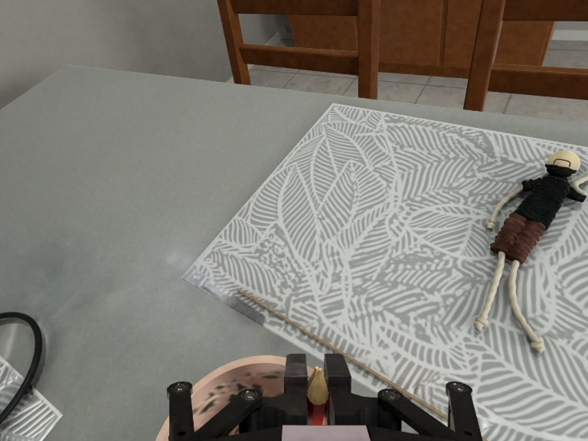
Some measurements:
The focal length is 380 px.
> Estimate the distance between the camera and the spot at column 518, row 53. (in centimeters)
153.8 cm
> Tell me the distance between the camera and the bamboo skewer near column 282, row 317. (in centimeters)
31.6 cm
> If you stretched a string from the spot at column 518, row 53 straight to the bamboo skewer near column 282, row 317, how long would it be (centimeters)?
171.5 cm
